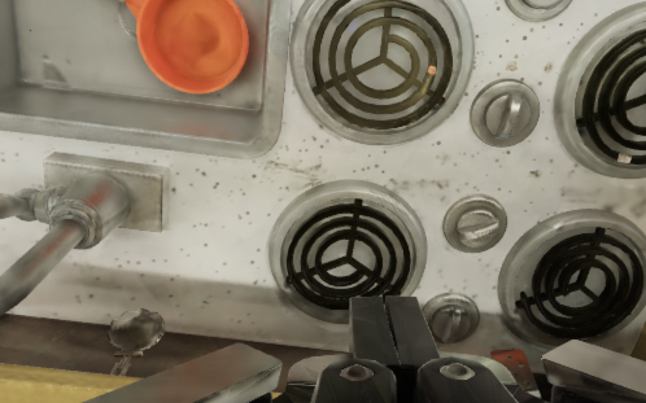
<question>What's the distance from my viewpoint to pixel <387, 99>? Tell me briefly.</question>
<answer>40.3 cm.</answer>
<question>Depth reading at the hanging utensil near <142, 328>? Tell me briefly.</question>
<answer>Close to 40.9 cm.</answer>
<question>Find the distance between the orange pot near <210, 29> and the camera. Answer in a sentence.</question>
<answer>The depth is 45.5 cm.</answer>
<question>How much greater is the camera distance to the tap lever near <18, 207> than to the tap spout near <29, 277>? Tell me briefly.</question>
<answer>Just about 6.9 cm.</answer>
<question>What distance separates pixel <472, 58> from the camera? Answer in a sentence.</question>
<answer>It's about 38.7 cm away.</answer>
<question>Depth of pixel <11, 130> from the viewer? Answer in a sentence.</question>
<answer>It's 42.3 cm away.</answer>
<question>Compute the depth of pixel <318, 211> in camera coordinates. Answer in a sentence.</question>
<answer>The depth is 43.4 cm.</answer>
